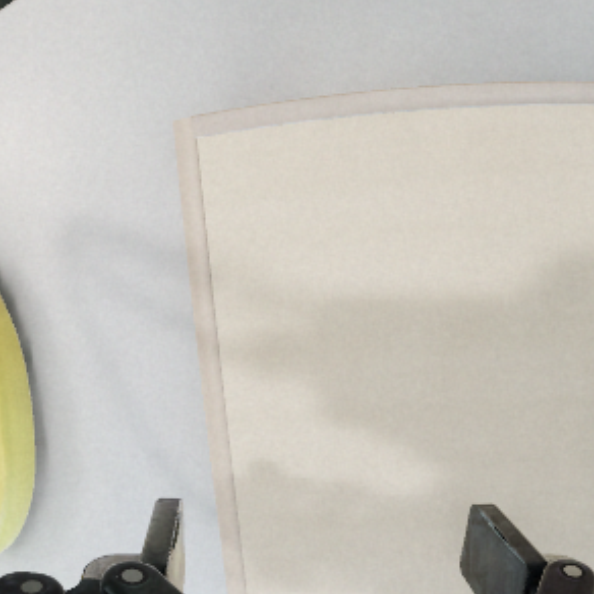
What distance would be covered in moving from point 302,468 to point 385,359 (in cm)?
5.2

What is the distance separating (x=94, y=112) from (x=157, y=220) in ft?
0.213

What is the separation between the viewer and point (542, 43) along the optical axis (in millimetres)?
253

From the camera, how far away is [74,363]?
0.992 ft

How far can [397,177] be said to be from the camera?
0.217 m

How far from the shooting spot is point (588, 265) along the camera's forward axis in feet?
0.680

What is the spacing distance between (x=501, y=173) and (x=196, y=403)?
0.566 feet

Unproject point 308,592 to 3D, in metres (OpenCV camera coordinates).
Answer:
(0.006, 0.118, 0.234)

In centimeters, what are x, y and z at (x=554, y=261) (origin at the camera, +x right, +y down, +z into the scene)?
(9.0, -1.5, 20.9)

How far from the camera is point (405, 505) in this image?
224mm

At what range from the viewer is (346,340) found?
0.224 meters

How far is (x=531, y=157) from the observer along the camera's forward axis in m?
0.208

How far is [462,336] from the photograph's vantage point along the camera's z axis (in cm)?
21.7

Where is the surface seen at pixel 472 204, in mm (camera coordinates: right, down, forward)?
(61, -33, 213)

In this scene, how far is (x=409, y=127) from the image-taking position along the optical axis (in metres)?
0.215
